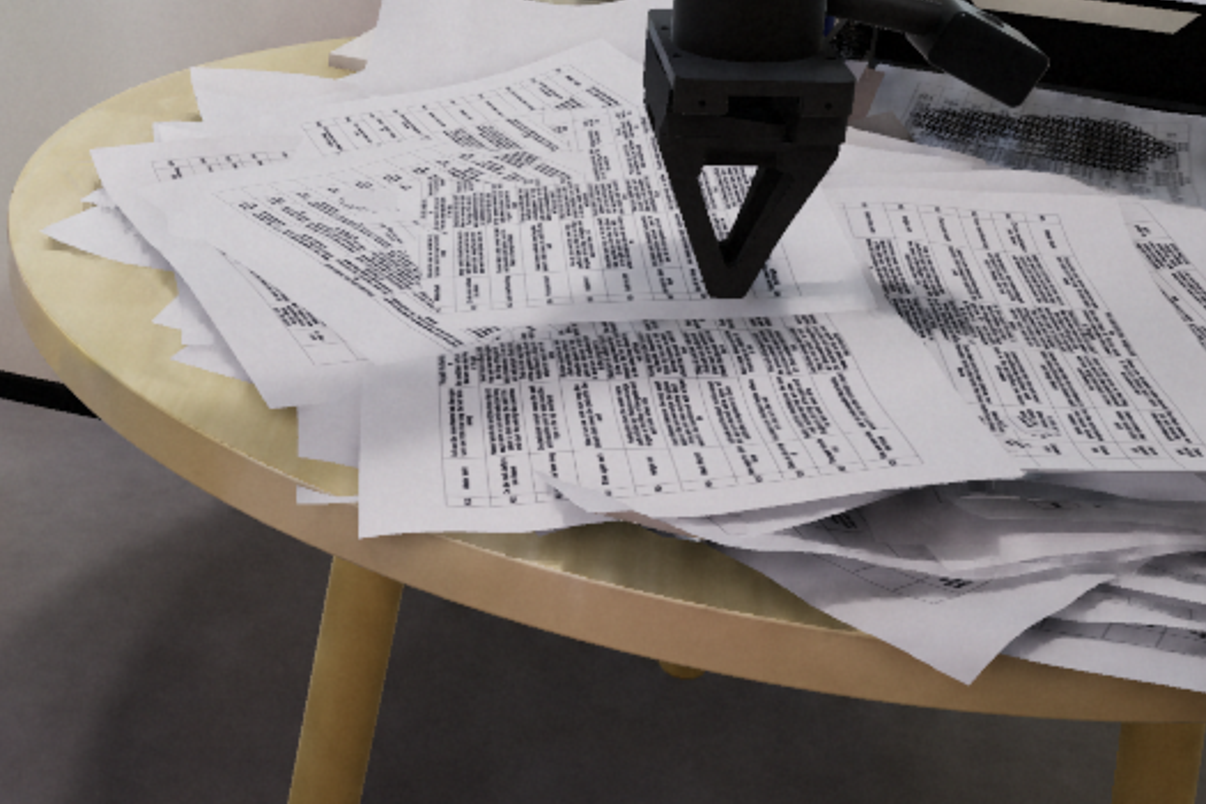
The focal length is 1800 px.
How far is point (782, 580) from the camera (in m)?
0.567
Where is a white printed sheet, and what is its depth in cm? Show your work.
Position in the image: (763, 403)
Edge pixels: (360, 404), (916, 334)
Span in pixels = sqrt((916 - 360)**2 + (404 - 334)**2) = 560 px
True span ~ 21.7 cm
Depth = focal length * true span / span in pixels = 1800 * 21.7 / 560 = 69.8 cm
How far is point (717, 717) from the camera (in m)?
1.274
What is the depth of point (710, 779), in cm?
120.7
